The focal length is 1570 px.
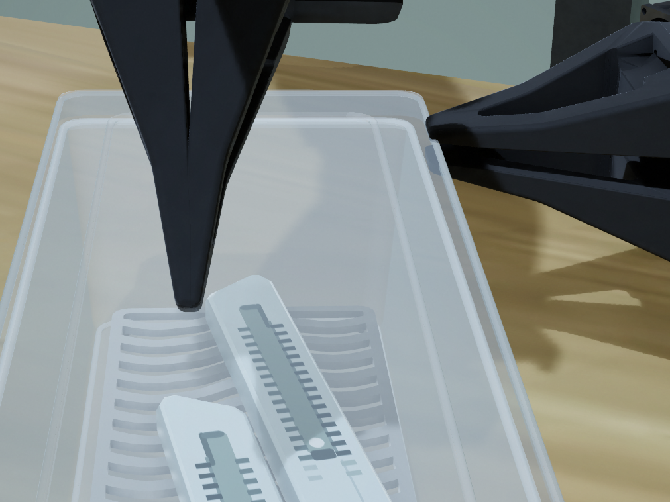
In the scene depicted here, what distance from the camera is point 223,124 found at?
0.328 m

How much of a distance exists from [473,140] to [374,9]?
0.270 feet

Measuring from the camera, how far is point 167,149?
32.9 centimetres

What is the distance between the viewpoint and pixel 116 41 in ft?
1.057

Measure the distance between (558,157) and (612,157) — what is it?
0.69 inches

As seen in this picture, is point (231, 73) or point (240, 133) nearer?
point (231, 73)

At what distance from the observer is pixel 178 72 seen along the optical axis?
0.325m

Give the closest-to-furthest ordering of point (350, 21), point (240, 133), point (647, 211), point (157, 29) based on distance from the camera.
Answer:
point (157, 29) → point (240, 133) → point (350, 21) → point (647, 211)

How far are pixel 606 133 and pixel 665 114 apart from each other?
0.056 ft

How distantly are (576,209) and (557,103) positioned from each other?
0.040 m

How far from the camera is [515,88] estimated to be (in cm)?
47.0

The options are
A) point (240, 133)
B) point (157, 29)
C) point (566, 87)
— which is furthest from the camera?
point (566, 87)

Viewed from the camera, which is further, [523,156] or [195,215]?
[523,156]

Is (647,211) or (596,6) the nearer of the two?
(647,211)

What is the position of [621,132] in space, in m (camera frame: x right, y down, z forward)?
(0.079, -0.033, 0.434)

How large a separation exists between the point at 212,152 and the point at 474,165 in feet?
0.461

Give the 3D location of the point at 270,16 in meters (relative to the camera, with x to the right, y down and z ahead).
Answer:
(-0.013, -0.048, 0.323)

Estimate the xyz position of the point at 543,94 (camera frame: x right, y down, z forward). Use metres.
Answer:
(0.062, -0.047, 0.467)

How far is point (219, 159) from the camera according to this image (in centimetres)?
33.0

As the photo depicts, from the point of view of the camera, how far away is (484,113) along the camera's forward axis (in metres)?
0.461

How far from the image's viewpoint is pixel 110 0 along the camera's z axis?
320 mm

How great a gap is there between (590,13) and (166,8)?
0.649 meters

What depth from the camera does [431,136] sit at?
453 mm
